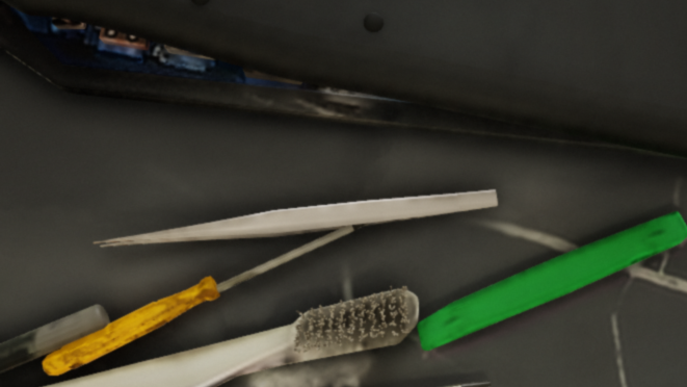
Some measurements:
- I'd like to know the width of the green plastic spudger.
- About 12 mm
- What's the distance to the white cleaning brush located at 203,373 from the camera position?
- About 242 mm
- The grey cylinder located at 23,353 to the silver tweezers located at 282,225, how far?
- About 83 mm
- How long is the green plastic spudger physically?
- About 90 mm
